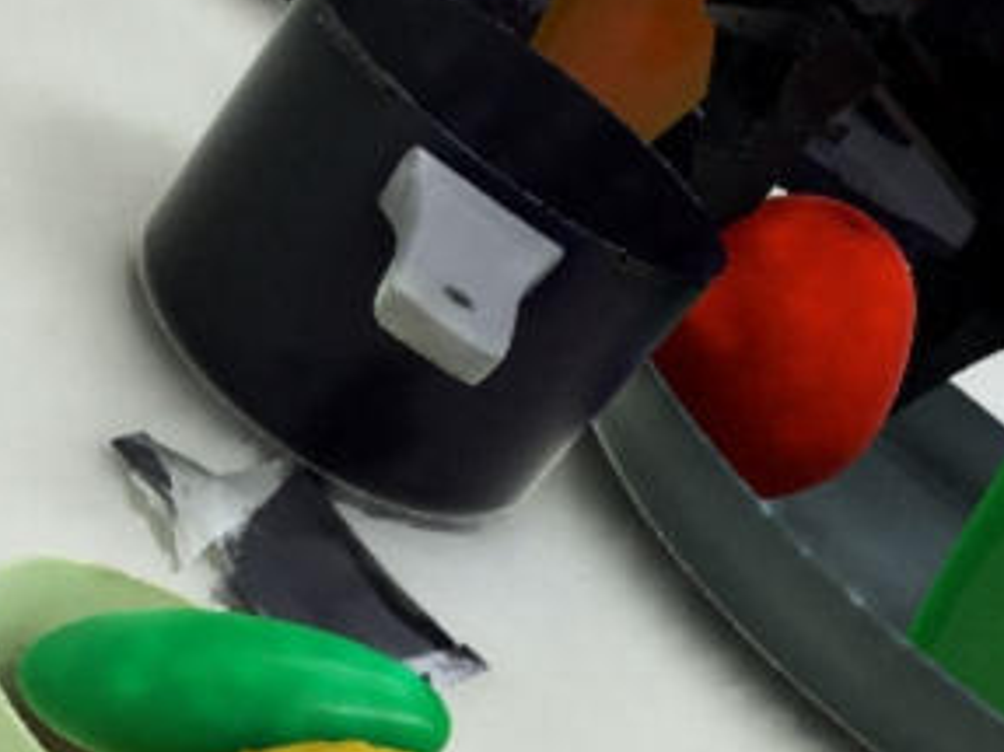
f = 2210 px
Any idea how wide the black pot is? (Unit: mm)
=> 106 mm
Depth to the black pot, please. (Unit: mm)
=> 402 mm
